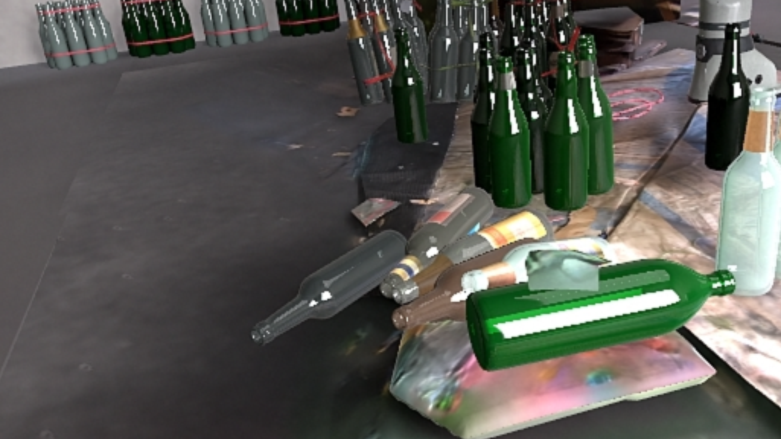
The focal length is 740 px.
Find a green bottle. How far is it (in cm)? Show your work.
Position in the image: (521, 331)
Endpoints: (467, 320), (697, 272)
Span in the image = sqrt((697 - 467)^2 + (320 - 272)^2) = 235 px
Actual span ≈ 26.1 cm
Distance = focal length * actual span / span in the image = 740 * 26.1 / 235 = 82.2 cm
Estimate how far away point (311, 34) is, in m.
3.335
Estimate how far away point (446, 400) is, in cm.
77.9
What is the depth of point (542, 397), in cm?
76.2
